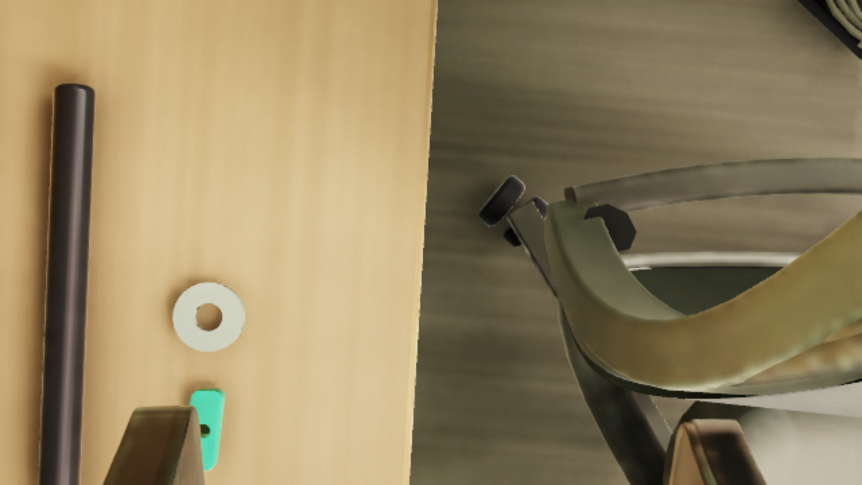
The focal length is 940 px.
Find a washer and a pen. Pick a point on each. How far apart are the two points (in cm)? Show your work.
Washer: pixel (233, 309), depth ≈ 26.9 cm
Pen: pixel (69, 394), depth ≈ 26.1 cm
Gap in the image plane ≈ 4.9 cm
Depth gap = 26.9 − 26.1 = 0.8 cm
Straight-line distance = √(gap in the image plane² + depth gap²) = √(4.9² + 0.8²) = 5.0 cm
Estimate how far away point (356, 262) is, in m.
0.272
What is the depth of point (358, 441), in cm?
27.3
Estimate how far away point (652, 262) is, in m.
0.457
